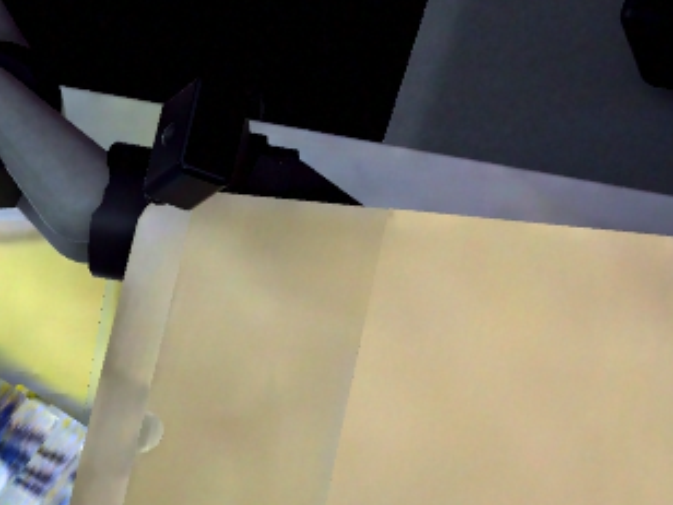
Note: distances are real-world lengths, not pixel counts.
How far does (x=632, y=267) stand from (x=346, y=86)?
102.8 cm

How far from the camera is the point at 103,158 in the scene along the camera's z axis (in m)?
1.428

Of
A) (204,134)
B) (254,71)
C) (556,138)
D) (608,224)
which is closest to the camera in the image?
(204,134)

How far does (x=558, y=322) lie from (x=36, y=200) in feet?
0.748

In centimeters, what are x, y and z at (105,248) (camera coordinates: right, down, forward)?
(-9.4, -0.2, 142.4)

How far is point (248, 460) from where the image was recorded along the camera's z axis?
135.8 cm

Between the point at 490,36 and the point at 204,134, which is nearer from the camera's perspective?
the point at 204,134

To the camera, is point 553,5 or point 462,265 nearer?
point 462,265

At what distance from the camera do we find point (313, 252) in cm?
138.8

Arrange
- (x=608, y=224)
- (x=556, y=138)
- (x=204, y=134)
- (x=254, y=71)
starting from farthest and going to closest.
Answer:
(x=254, y=71) → (x=556, y=138) → (x=608, y=224) → (x=204, y=134)

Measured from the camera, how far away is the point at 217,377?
1376mm

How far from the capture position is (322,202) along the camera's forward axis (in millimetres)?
1416

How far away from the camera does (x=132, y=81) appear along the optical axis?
2411 mm

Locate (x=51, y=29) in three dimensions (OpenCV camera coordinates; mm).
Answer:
(-200, -157, 2445)

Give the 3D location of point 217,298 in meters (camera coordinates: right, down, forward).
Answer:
(-0.048, 0.018, 1.390)

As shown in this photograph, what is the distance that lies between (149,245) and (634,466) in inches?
8.82

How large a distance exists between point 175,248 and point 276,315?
54mm

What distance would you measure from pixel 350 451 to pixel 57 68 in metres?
1.118

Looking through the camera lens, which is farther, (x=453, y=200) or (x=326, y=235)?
(x=453, y=200)

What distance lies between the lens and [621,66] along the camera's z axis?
6.901 feet

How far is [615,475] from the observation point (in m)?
1.321

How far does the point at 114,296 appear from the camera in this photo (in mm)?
1542

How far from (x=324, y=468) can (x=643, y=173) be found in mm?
757
